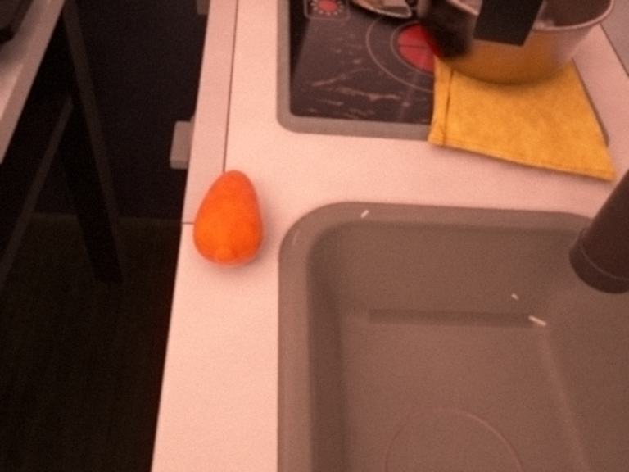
- How far apart, point to point, are the orange toy food seen at x=235, y=201 and pixel x=625, y=286? Round it. Reply in plain English.
- Best guess: 16 centimetres.
- Need depth of pixel x=84, y=70 from the camera. Round it. Reply in plain English.
- Around 63 centimetres.
- Estimate the distance from the camera to the orange toy food seen at x=235, y=201. Round it. Reply in plain English.
- Somewhere near 28 centimetres.
- Measure pixel x=84, y=70 to pixel x=477, y=449, straight line. Round it. Reply in plain English.
- The distance is about 53 centimetres.
- Which one is more in the foreground, pixel x=502, y=412 or pixel x=113, y=402? Reply in plain English.
- Pixel x=502, y=412 sits closer.
- How far are pixel x=113, y=402 and pixel x=228, y=429 from each other? Round it. Reply in plain English.
- 59 centimetres or so.
- Find the distance between pixel x=502, y=412 and pixel x=571, y=20. Round it. Reply in plain English.
- About 25 centimetres apart.
